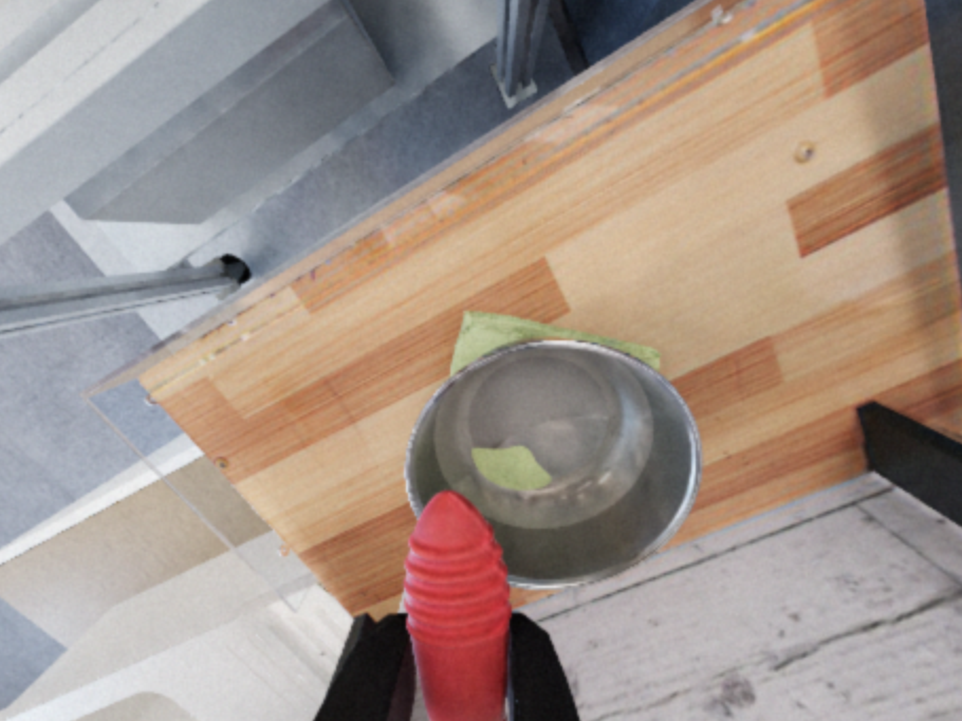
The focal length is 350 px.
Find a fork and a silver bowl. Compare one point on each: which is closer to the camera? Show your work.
Fork: pixel (461, 707), depth ~ 8.2 cm
Silver bowl: pixel (576, 426), depth ~ 19.2 cm
Compare the depths: 8.2 < 19.2
Closer to the camera: fork
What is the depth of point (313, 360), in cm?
18.9
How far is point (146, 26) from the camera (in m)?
0.148
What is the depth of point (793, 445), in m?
0.204
